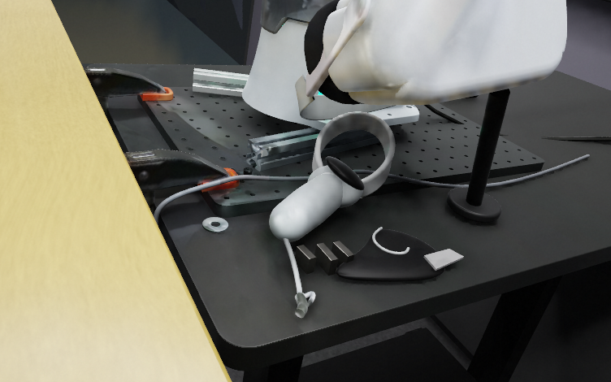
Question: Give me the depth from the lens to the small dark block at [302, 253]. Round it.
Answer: It's about 39 centimetres away.

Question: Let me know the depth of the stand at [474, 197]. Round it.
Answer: Somewhere near 50 centimetres.

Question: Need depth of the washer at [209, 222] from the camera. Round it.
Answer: That's 43 centimetres.

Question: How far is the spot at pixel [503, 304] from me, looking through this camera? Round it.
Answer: About 120 centimetres.

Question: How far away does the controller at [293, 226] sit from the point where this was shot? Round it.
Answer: About 39 centimetres.

